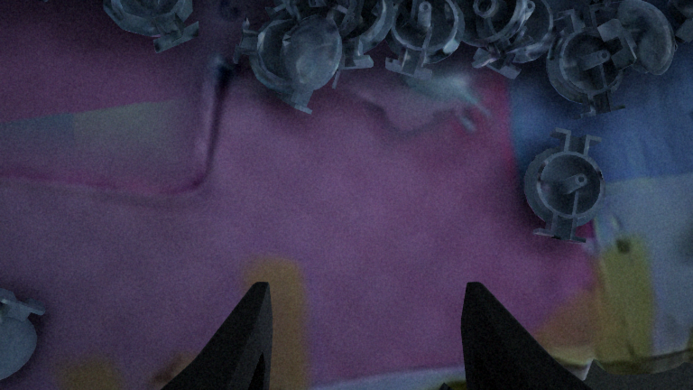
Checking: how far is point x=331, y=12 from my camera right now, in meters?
0.179 m
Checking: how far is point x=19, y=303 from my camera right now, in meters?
0.175 m
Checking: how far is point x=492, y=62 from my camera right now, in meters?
0.185 m
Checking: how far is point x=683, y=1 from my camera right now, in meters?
0.179 m
